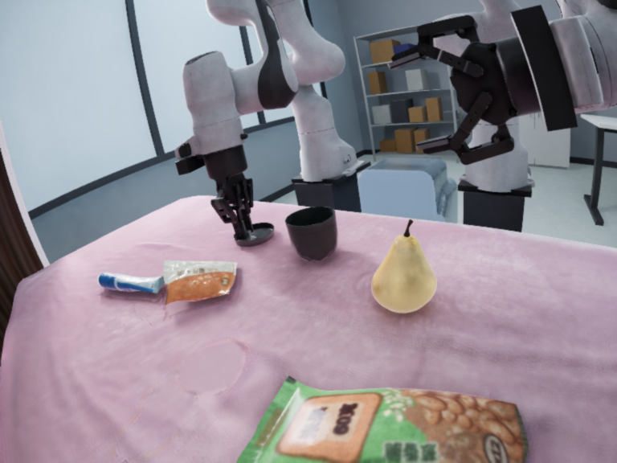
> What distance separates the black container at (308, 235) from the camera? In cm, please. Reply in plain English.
The z-distance from the camera to the black container at (308, 235) is 42.5 cm.
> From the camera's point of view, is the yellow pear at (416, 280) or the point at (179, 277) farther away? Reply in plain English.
Given the point at (179, 277) and the yellow pear at (416, 280), the farther one from the lens is the point at (179, 277).
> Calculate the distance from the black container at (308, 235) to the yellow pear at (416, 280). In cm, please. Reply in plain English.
The distance from the black container at (308, 235) to the yellow pear at (416, 280) is 17.7 cm.
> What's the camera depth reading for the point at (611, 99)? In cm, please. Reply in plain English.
Measured from the camera, the point at (611, 99) is 14.5 cm away.
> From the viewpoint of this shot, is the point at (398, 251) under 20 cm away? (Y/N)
N
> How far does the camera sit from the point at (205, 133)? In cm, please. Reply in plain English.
The point at (205, 133) is at a depth of 46.8 cm.
